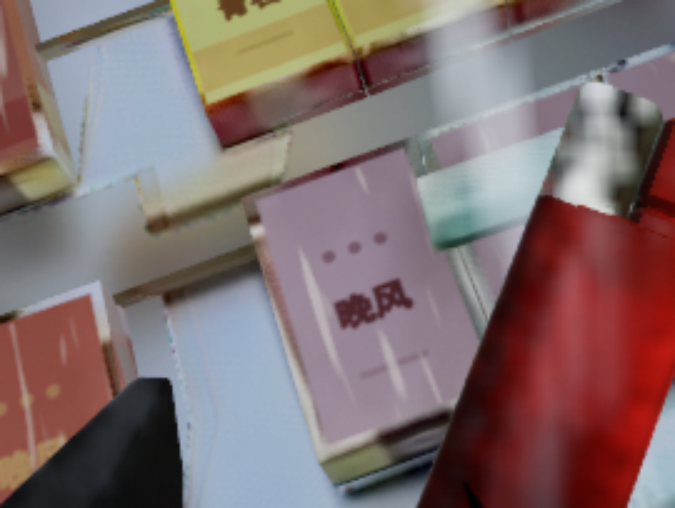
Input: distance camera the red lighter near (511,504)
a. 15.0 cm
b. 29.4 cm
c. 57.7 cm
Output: a
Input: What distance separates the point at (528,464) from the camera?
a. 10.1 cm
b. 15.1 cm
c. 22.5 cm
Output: b
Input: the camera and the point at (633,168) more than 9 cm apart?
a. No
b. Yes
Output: b
